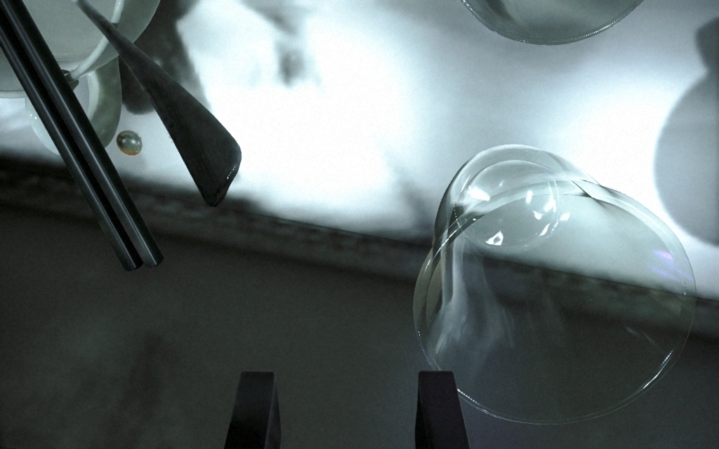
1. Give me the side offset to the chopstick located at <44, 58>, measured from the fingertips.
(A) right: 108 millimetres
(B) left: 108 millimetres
B
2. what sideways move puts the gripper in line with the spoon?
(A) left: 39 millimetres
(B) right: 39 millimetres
A
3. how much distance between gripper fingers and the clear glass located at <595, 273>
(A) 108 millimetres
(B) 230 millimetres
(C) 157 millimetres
C
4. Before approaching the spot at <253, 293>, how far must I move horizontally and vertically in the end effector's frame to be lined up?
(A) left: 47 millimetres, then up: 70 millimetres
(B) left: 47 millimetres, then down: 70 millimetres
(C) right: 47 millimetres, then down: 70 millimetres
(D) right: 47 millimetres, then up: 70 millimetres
B
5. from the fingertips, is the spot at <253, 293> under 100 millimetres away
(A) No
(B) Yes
A
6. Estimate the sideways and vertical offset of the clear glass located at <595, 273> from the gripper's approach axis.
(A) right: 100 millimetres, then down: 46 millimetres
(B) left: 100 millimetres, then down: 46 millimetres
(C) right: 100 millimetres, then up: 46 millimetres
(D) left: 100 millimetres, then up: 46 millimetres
A
